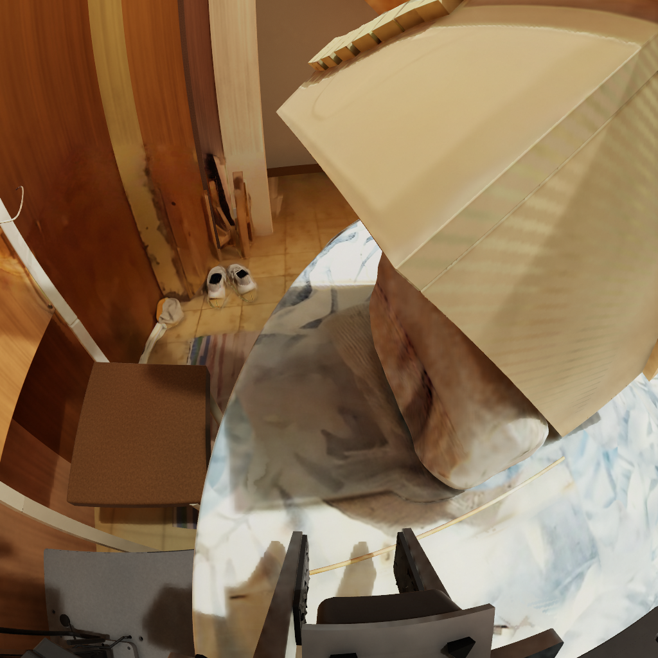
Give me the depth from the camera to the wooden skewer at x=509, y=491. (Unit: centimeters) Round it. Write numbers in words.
Sixteen centimetres.
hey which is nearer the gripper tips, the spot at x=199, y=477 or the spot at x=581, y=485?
The spot at x=581, y=485.
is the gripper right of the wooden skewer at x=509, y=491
No.
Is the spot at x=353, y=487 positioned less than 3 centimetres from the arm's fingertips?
No.
